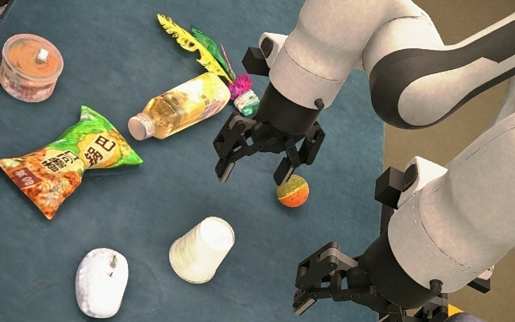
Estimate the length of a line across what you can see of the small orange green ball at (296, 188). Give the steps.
Actual span ≈ 5.2 cm
Opposite edges: (280, 201), (306, 181)
Span in pixels = √((306 − 280)² + (201 − 181)²) = 33 px
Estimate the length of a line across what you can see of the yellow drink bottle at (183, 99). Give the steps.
Actual span ≈ 6.8 cm
Opposite edges: (177, 86), (196, 123)
Span in pixels = √((196 − 177)² + (123 − 86)²) = 42 px
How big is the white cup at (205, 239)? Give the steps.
Actual span ≈ 10.0 cm
Opposite edges: (181, 277), (219, 218)
Span in pixels = √((219 − 181)² + (277 − 218)²) = 70 px
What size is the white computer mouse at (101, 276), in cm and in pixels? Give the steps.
Actual span ≈ 9.6 cm
Opposite edges: (90, 316), (109, 249)
Span in pixels = √((109 − 90)² + (316 − 249)²) = 70 px
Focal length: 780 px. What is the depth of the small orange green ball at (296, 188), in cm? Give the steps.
Depth = focal length × actual span / span in pixels = 780 × 5.2 / 33 = 122.9 cm
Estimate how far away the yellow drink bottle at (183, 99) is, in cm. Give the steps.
Depth = focal length × actual span / span in pixels = 780 × 6.8 / 42 = 126.3 cm
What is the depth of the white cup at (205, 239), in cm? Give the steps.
Depth = focal length × actual span / span in pixels = 780 × 10.0 / 70 = 111.4 cm
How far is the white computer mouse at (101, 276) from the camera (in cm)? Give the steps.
Depth = focal length × actual span / span in pixels = 780 × 9.6 / 70 = 107.0 cm
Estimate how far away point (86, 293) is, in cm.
99.7
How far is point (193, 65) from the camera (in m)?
1.366
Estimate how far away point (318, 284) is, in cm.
76.7
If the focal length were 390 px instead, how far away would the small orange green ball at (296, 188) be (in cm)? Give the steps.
Depth = focal length × actual span / span in pixels = 390 × 5.2 / 33 = 61.5 cm
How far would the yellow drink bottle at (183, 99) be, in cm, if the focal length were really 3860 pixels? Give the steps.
Depth = focal length × actual span / span in pixels = 3860 × 6.8 / 42 = 625.0 cm
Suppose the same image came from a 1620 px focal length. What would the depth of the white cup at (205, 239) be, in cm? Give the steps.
Depth = focal length × actual span / span in pixels = 1620 × 10.0 / 70 = 231.4 cm
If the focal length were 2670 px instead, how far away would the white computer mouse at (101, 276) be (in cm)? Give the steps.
Depth = focal length × actual span / span in pixels = 2670 × 9.6 / 70 = 366.2 cm
